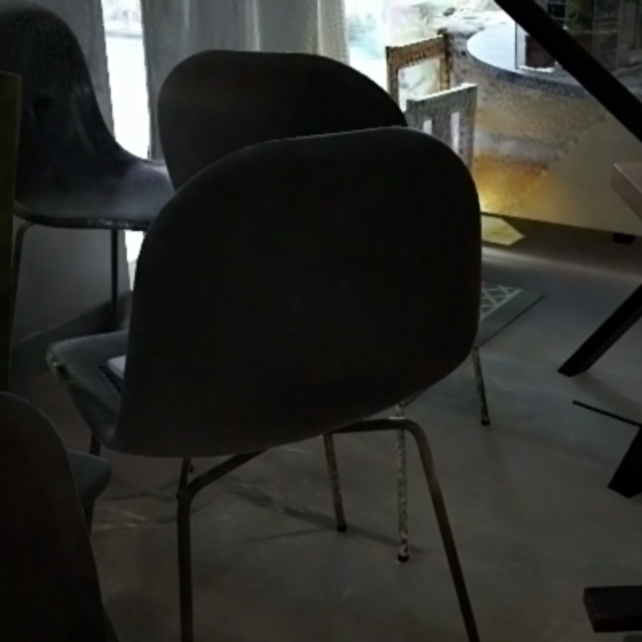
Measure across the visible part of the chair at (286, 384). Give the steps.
Physical size ≈ 45.6 cm
Edge pixels: (61, 384), (434, 384)
Size in the image = 434 − 61 = 373 px
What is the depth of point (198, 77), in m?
1.647
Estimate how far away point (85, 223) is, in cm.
199.2
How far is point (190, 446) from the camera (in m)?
1.208
